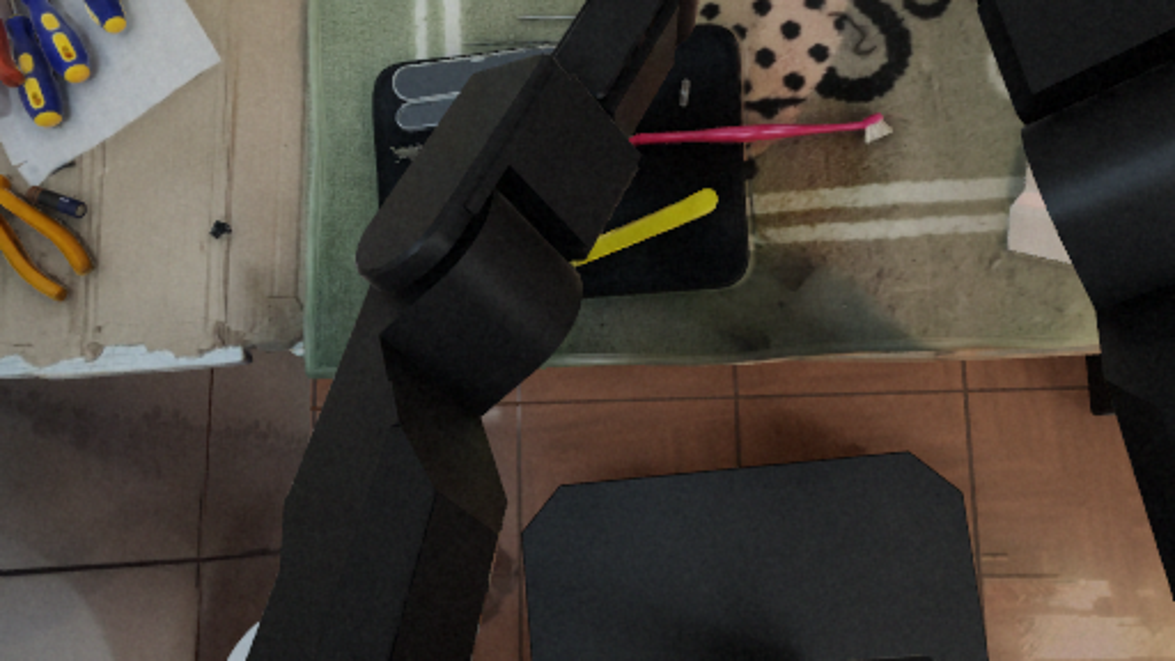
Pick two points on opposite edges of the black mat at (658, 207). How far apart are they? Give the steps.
Physical span ≈ 12.5 cm
Endpoints: (654, 144), (664, 293)
Apparent span = √((664 − 654)² + (293 − 144)²) = 149 px
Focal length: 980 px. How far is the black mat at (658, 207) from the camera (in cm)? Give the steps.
Depth = focal length × physical span / apparent span = 980 × 12.5 / 149 = 82.2 cm
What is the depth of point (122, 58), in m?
0.875
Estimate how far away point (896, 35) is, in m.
0.799
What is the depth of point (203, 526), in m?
1.351
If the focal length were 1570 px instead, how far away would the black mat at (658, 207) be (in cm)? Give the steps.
Depth = focal length × physical span / apparent span = 1570 × 12.5 / 149 = 131.7 cm
